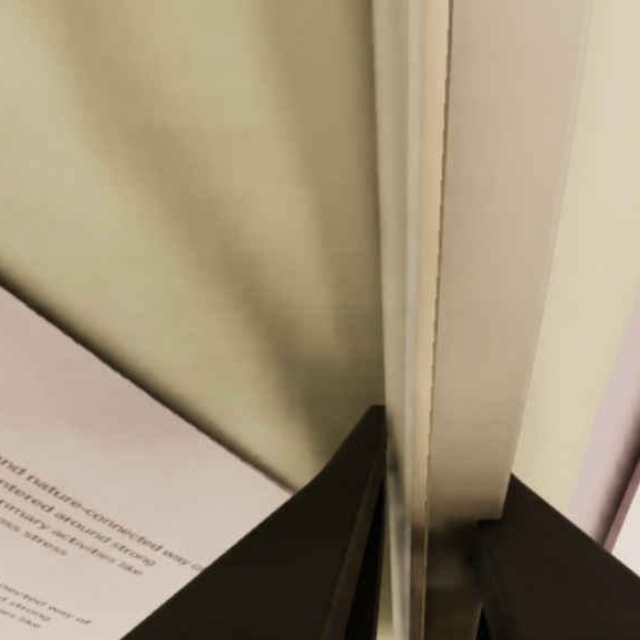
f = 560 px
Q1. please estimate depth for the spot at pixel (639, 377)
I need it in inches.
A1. 3.9 inches

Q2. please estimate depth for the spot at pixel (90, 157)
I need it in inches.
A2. 4.9 inches

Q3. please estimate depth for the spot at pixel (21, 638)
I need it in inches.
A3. 8.7 inches

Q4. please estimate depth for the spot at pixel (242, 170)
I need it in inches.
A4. 4.8 inches

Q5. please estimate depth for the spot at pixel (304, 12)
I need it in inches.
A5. 4.1 inches

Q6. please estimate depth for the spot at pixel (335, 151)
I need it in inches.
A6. 4.6 inches

